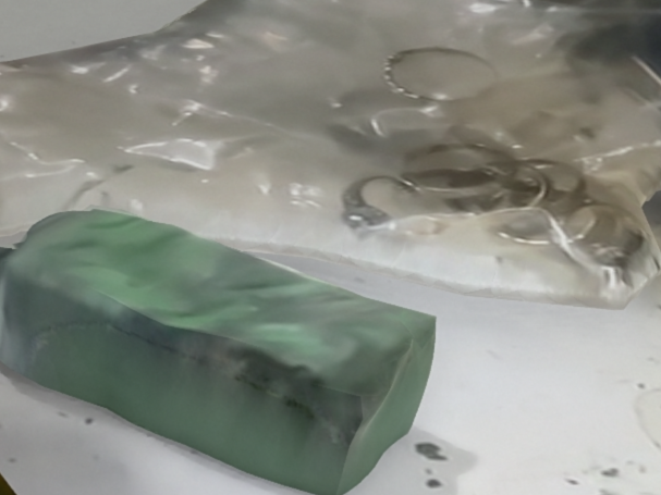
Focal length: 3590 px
1. In this image, which is closer: the green marbled block @ (225, 382) or the surface at (600, 94)?
green marbled block @ (225, 382)
2. how far away is the surface at (611, 132) from the camera in this shot
Answer in cm. Round it. Leave out the unit.
66
3. The clear plastic bag @ (476, 138) — depth in cm? Round it. Leave out the unit.
65
